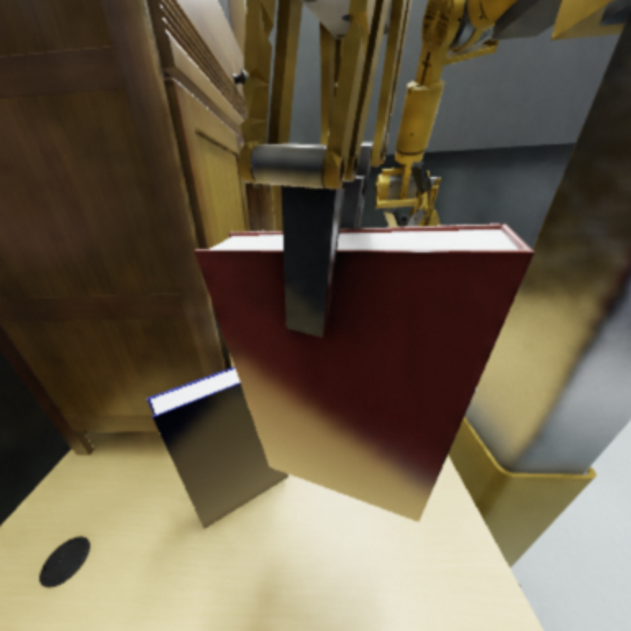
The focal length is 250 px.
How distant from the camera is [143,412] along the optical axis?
406 millimetres

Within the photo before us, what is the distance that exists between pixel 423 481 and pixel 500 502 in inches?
17.74

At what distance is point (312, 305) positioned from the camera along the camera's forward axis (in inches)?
4.97

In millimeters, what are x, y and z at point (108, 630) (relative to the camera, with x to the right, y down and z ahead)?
(-256, 389, 242)

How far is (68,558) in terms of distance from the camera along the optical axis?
29.6cm

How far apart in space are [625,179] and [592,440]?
0.370 m

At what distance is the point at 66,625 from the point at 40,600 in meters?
0.058

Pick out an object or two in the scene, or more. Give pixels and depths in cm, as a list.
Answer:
- red book (464, 282): 11.3 cm

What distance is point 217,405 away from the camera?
288 mm

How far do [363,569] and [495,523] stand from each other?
1.185 ft

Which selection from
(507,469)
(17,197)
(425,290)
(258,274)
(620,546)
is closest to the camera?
(425,290)

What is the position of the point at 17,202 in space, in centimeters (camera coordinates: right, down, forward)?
(-35.1, -12.8, 27.1)

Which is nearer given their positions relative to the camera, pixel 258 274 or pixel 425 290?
pixel 425 290

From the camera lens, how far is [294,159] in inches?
2.96

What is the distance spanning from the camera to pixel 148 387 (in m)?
0.385

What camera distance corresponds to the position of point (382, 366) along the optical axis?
5.81 inches

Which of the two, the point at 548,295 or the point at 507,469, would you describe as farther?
the point at 507,469

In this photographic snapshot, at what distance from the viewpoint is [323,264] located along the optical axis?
0.112 metres
